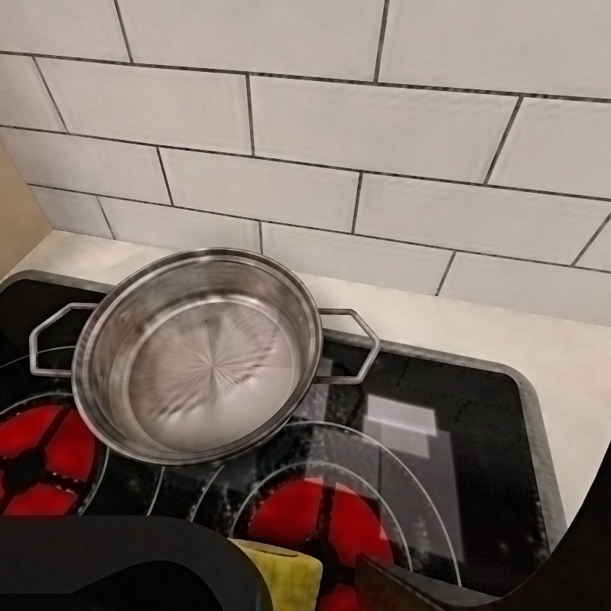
> How far do I shift left or right to line up with the point at column 609, row 309? Answer in meters. Round it.
right 0.17 m
> What advance is still needed to bring the fingertips level with the point at column 315, row 213? Answer in meters. Round it.
0.09 m
> What's the left/right, up/down, in/out move that gets the jaws onto the silver metal pot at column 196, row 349? Answer in meters. Round it.
left 0.03 m, up 0.03 m, forward 0.08 m
> Would moving the gripper 0.1 m in its pointing direction leave it still before the point at column 609, row 309? Yes or no?
no
